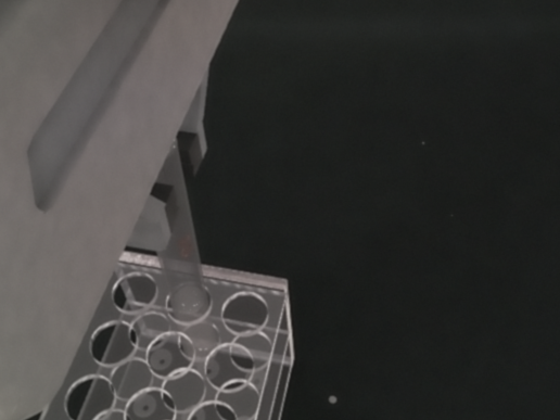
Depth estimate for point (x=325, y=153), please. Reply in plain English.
Measured from the camera, point (x=325, y=153) is 43.7cm away.
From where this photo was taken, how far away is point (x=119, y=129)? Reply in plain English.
The range from the camera to point (x=119, y=129) is 15.0cm.
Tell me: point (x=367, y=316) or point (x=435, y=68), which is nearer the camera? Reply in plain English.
In this photo, of point (x=367, y=316) and point (x=435, y=68), the one closer to the camera is point (x=367, y=316).
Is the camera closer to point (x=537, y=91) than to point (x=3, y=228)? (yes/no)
No
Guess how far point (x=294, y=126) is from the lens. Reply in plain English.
The depth of point (x=294, y=126) is 45.3cm.
